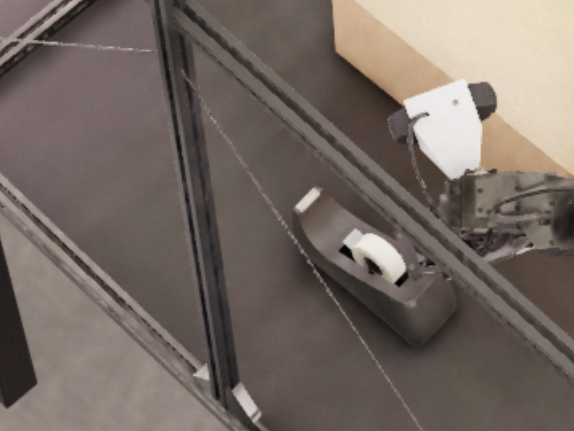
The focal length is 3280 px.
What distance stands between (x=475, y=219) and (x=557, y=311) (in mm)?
386

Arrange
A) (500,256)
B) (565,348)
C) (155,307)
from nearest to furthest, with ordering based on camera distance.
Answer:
(565,348) < (500,256) < (155,307)

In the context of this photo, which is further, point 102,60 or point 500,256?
point 102,60

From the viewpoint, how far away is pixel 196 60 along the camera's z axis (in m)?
3.199

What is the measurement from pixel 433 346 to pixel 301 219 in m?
0.169

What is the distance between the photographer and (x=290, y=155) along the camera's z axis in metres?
3.142

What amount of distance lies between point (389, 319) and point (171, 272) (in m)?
0.216

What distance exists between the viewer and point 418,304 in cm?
299.5

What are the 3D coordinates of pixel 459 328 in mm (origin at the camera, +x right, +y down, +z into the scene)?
(160, 105, 3042)

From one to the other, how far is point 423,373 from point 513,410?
91 mm

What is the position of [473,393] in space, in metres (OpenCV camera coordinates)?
(0.171, 0.163, 3.009)

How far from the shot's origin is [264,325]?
3.053 m

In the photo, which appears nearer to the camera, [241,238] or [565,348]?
[565,348]

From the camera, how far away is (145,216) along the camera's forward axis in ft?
10.225

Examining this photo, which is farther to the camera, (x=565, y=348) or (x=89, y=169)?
(x=89, y=169)

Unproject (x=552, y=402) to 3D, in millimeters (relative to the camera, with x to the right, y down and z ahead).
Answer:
(243, 171, 3000)

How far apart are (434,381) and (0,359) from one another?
34.26 inches

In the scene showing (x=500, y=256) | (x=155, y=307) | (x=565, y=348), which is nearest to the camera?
(x=565, y=348)

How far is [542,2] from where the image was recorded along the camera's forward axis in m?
3.065

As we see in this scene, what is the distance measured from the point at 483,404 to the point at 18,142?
20.73 inches

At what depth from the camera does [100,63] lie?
3.203 metres

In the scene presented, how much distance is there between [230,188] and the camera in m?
3.127

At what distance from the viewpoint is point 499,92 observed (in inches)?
118.84
